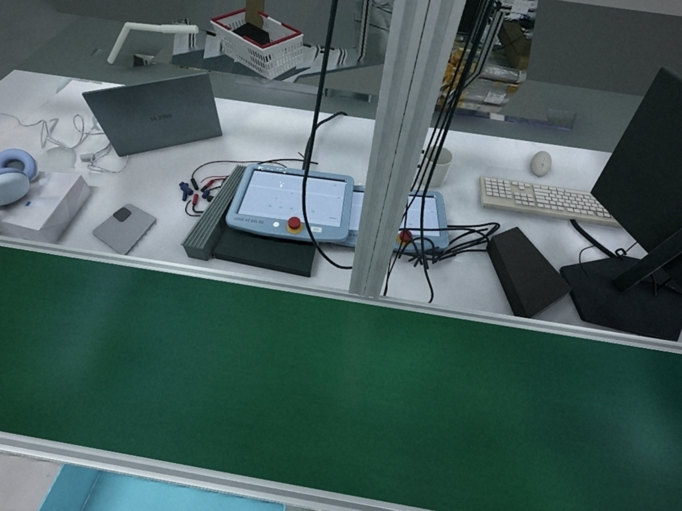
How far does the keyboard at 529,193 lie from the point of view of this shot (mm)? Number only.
1126
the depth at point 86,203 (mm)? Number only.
1052
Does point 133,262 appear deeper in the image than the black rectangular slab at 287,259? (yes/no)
no
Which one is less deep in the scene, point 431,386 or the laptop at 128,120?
point 431,386
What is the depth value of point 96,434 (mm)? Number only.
485
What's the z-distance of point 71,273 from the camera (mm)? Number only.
616
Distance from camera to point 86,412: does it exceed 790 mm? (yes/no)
no
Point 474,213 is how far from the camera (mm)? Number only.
1098
